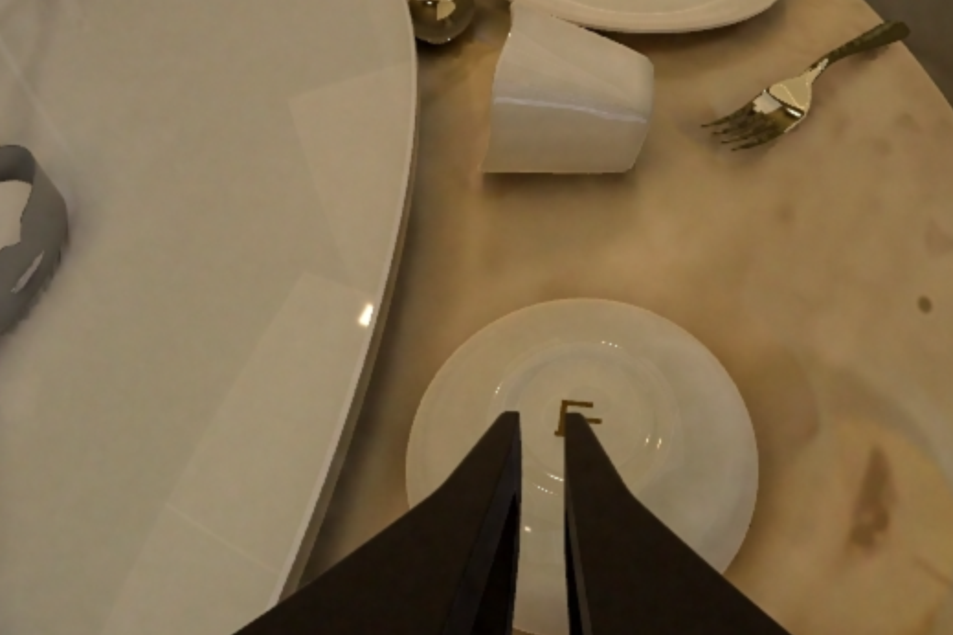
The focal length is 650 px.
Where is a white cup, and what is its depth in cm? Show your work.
Pixel: (588, 114)
Opposite edges: (492, 85), (653, 112)
Size in pixels = √((653 - 492)² + (112 - 85)²) = 163 px
Actual size ≈ 6.6 cm
Distance from the camera = focal length × actual size / size in pixels = 650 × 6.6 / 163 = 26.3 cm
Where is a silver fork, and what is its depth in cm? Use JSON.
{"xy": [783, 112], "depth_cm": 31.1}
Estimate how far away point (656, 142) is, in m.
0.303
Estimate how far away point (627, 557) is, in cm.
6.1
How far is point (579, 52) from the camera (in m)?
0.255
